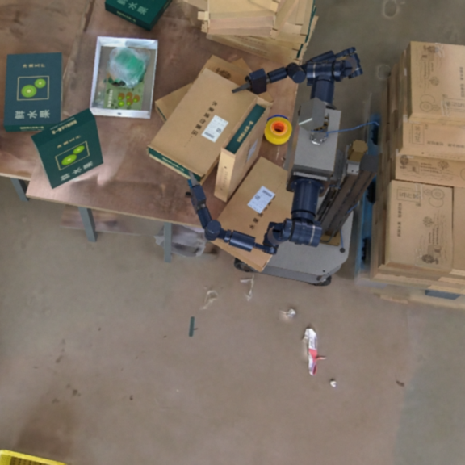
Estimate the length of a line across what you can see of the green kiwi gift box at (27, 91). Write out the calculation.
Physical size ≈ 30.5 cm
Opposite edges: (4, 91), (62, 92)
Size in the image = √((62 − 4)² + (92 − 91)²) = 58 px
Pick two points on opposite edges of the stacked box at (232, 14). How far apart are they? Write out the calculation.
Physical size ≈ 31.6 cm
Opposite edges: (208, 14), (275, 14)
Size in the image = 275 − 208 = 67 px
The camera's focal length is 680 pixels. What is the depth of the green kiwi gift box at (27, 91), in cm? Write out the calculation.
Distance = focal length × physical size ÷ size in the image = 680 × 30.5 ÷ 58 = 357.6 cm
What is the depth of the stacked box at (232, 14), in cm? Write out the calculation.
Distance = focal length × physical size ÷ size in the image = 680 × 31.6 ÷ 67 = 320.7 cm
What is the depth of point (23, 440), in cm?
370.8
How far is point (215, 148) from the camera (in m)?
3.249
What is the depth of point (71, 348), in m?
3.878
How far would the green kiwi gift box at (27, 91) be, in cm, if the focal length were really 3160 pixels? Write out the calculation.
Distance = focal length × physical size ÷ size in the image = 3160 × 30.5 ÷ 58 = 1661.7 cm
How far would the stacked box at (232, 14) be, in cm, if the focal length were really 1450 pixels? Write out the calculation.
Distance = focal length × physical size ÷ size in the image = 1450 × 31.6 ÷ 67 = 683.9 cm
